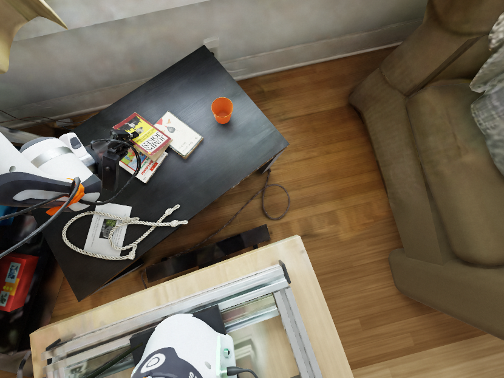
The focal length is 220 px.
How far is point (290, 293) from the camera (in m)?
0.417
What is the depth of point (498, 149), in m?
0.700
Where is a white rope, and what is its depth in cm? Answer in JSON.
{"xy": [132, 252], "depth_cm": 72.8}
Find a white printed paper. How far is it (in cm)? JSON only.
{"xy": [93, 239], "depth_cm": 75.1}
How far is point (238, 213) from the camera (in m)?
1.194
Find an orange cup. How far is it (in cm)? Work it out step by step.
Location: (226, 107)
Edge pixels: (222, 97), (222, 123)
Span in pixels = 123 - 97 = 26 px
True span ≈ 9.5 cm
Distance = focal length · true span / span in pixels = 220 · 9.5 / 26 = 80.4 cm
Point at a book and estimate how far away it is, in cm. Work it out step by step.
Location: (181, 141)
Edge pixels: (159, 119), (194, 149)
Span in pixels = √((194 - 159)² + (149 - 119)²) = 46 px
True span ≈ 18.1 cm
Distance = focal length · true span / span in pixels = 220 · 18.1 / 46 = 86.6 cm
